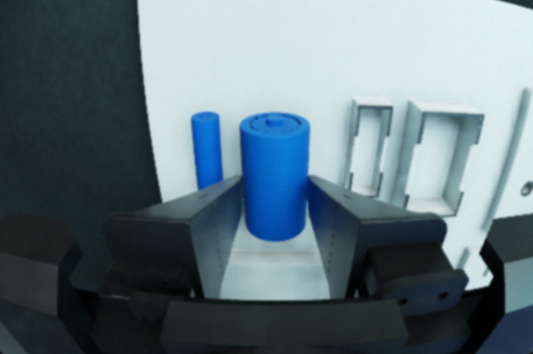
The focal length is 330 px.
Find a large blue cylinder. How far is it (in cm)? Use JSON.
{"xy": [275, 161], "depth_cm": 14.0}
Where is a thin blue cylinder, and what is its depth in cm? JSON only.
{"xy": [201, 140], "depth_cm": 16.0}
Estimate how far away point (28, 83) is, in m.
0.166
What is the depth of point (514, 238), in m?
0.071
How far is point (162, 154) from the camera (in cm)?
17.9
